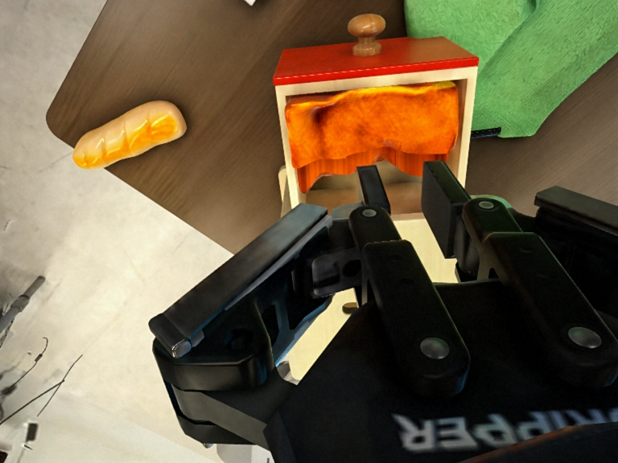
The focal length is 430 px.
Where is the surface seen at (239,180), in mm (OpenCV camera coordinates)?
(-62, -46, 381)

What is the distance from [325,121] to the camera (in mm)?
253

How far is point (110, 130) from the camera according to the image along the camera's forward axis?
0.336 meters

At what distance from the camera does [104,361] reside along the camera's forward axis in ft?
5.136

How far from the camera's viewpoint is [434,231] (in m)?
0.153

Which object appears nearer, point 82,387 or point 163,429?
point 82,387

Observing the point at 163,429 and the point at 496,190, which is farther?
the point at 163,429

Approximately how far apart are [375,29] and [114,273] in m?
1.299

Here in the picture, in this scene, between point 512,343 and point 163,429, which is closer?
point 512,343

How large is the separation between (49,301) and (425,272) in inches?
63.37

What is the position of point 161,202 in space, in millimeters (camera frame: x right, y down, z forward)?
(-137, -27, 394)

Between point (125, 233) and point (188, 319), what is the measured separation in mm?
1290

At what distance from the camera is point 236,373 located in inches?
3.15

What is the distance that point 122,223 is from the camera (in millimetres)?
1247

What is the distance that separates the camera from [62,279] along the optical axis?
136.4cm

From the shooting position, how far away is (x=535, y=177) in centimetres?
37.5

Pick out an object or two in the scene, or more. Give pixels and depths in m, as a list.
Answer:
- bread loaf (130,138): 0.335 m

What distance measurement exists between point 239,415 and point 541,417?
5.2 cm
